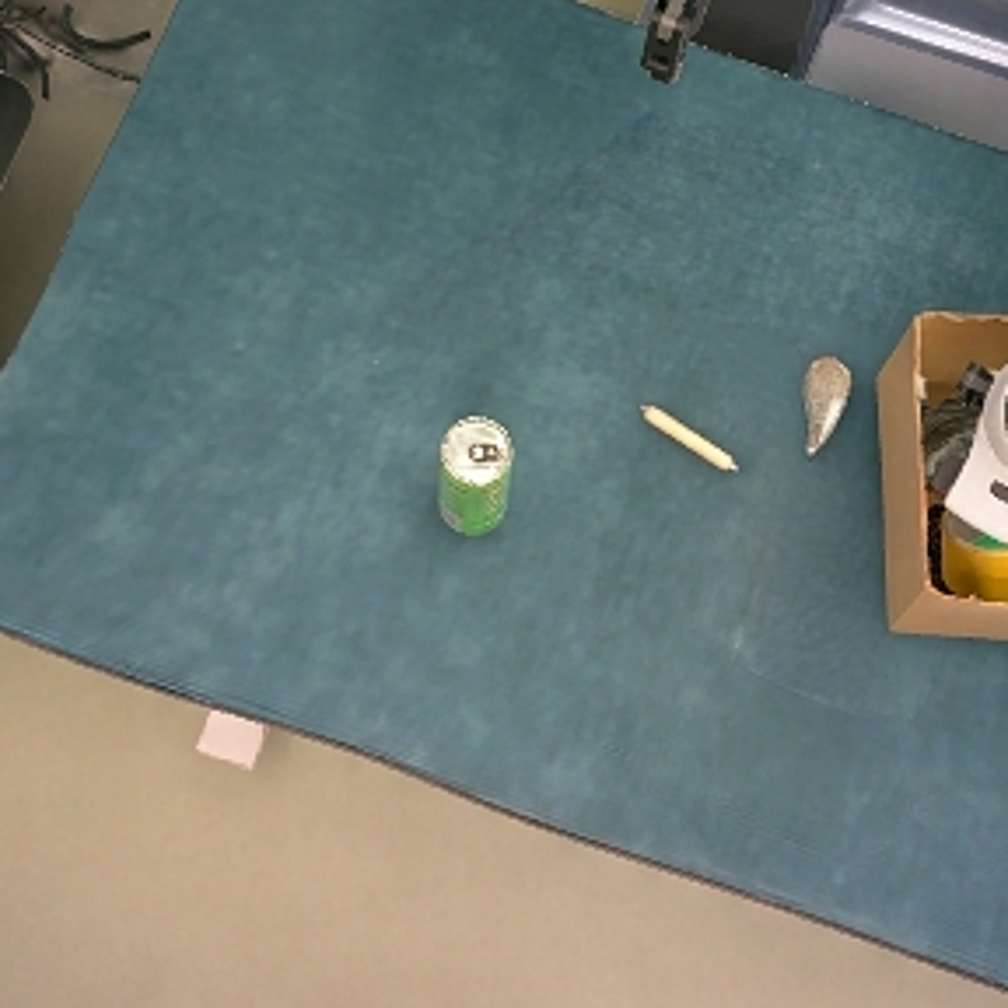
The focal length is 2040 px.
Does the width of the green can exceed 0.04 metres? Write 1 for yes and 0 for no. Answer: 1
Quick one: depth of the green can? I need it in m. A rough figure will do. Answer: About 1.6 metres.
